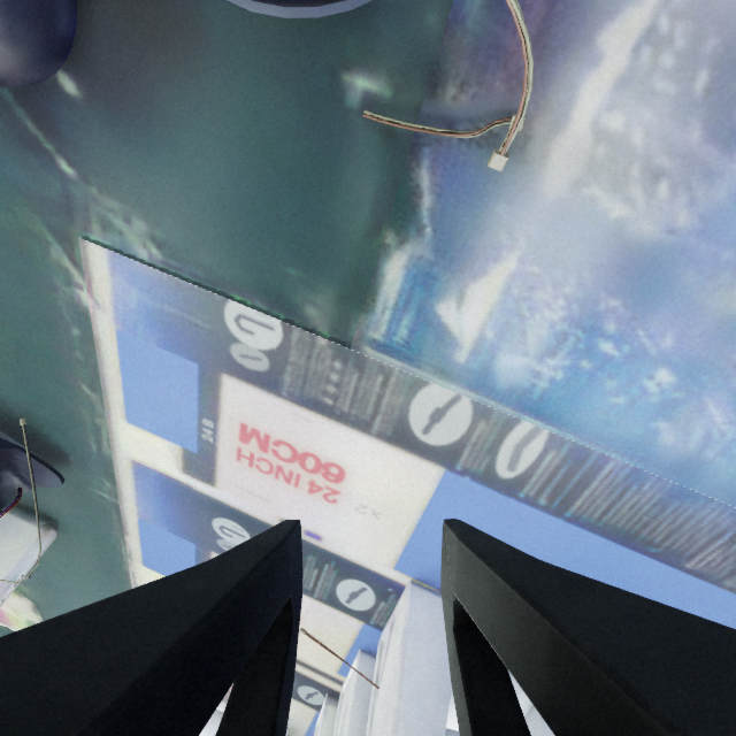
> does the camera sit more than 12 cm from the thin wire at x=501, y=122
Yep.
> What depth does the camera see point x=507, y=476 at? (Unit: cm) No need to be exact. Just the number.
29
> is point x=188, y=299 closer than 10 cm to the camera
Nope.
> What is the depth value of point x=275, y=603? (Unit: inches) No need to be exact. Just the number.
3
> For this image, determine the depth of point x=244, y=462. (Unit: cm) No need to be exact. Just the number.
36
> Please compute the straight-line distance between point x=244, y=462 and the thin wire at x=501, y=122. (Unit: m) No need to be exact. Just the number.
0.25
